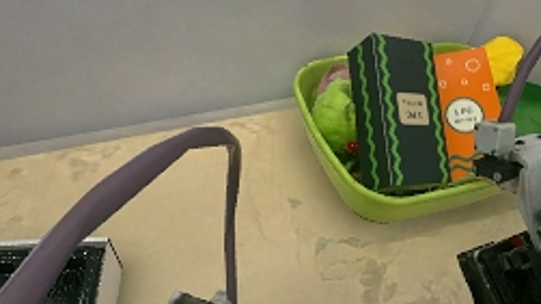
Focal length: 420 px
Input: What's the camera's distance to the light green vegetable near x=326, y=119? (in inches) Format: JSON
Output: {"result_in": 20.3}
Input: Is it the case that the surface at x=33, y=26 lies farther from the camera than the green basket near x=304, y=91? Format: JSON
Output: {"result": false}
Input: How much distance lies between the green basket near x=304, y=91 and the light green vegetable near x=326, y=119, point to point? (in inches) Format: JSON
Output: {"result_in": 4.7}
Input: Estimate the distance that separates the surface at x=526, y=65 and the surface at x=393, y=26. (in inches) Format: JSON
Output: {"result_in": 17.7}
Input: Please give distance of the surface at x=253, y=31 from the surface at x=289, y=259. (in inches) Format: JSON
Output: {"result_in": 12.0}
Input: How far from the surface at x=33, y=26 is the surface at x=134, y=231? (in inches) Format: JSON
Output: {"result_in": 9.7}
